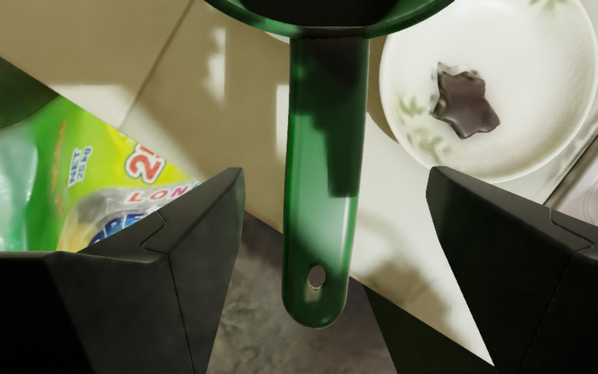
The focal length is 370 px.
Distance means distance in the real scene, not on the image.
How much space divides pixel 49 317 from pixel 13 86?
0.43 meters

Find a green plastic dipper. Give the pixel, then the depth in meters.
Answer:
(320, 215), 0.140 meters

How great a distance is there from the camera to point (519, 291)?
0.230ft

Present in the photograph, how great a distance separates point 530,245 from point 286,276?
0.10 meters

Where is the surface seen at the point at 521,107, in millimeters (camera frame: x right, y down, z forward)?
(135, -48, 224)

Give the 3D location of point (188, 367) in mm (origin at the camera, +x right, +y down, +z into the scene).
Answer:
(-21, 34, 69)

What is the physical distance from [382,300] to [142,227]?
2.450ft

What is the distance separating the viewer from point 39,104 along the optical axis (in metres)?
0.29

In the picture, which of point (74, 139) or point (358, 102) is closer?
point (358, 102)

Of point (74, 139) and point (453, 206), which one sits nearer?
point (453, 206)

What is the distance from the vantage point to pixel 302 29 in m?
0.13

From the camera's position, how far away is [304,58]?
0.423 ft

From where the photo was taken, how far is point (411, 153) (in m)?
0.21

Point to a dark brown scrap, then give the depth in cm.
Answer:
[470, 98], 21.7 cm

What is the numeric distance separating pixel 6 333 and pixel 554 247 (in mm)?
76

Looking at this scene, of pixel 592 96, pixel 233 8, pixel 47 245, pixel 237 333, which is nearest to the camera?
pixel 233 8

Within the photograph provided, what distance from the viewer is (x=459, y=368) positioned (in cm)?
46.5

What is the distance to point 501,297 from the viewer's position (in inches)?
2.98

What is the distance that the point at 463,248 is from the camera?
88 mm
